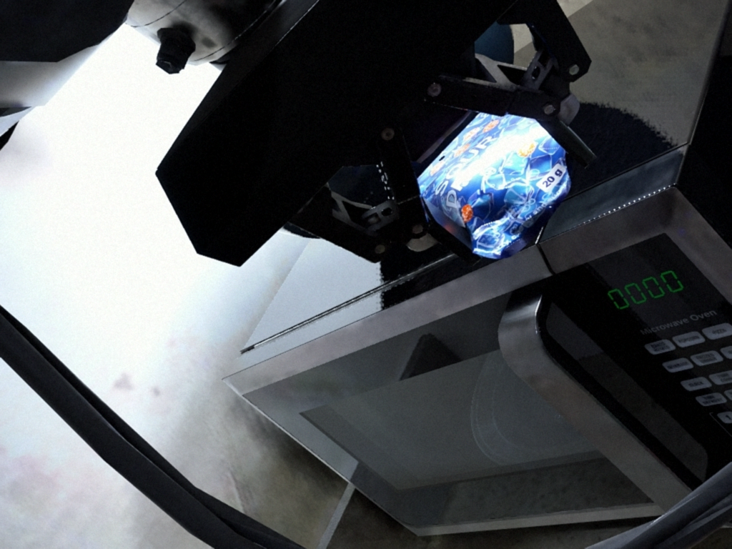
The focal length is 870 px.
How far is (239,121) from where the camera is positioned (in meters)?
0.254

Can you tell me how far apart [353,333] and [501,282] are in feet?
0.486

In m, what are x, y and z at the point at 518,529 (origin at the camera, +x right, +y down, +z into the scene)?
(0.138, 0.230, 0.785)

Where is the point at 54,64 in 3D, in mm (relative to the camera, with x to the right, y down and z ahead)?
(-67, -45, 186)

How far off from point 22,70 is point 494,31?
17.89 inches

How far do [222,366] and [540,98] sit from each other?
0.524m

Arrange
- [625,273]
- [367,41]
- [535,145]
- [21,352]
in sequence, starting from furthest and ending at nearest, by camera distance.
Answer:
[625,273] → [535,145] → [367,41] → [21,352]

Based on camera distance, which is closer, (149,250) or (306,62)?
(306,62)

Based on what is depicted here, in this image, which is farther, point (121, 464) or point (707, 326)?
point (707, 326)

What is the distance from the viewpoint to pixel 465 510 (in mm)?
748

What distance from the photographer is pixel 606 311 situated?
487 mm

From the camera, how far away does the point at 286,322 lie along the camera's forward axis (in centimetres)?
74.8

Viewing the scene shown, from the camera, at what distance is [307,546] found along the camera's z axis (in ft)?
2.665

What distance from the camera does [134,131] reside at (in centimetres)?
83.2

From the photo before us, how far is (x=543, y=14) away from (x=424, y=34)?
12.8cm

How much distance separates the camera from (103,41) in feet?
0.634

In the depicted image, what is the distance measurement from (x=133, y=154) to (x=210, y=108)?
59.2 centimetres

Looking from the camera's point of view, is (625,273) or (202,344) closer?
(625,273)

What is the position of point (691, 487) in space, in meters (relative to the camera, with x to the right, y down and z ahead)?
(0.194, 0.127, 0.517)

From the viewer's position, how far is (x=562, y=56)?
351 millimetres

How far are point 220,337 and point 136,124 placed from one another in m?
0.221

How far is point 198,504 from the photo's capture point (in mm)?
190

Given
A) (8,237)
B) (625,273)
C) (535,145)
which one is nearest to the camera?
(535,145)
